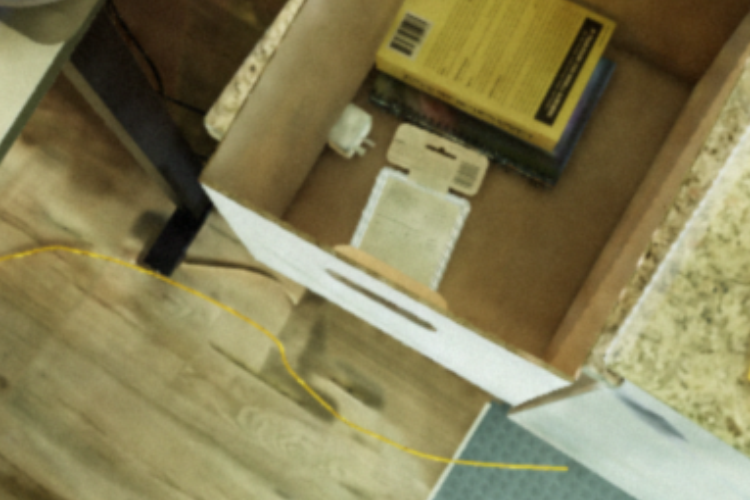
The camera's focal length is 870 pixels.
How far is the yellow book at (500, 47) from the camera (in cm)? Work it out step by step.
True size ≈ 20.0 cm
Endpoints: (405, 2), (583, 88)
Apparent size = √((583 − 405)² + (88 − 2)²) = 198 px
Depth = focal length × true size ÷ apparent size = 870 × 20.0 ÷ 198 = 87.9 cm
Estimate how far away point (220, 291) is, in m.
1.753
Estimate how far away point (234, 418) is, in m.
1.721
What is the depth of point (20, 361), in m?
1.742
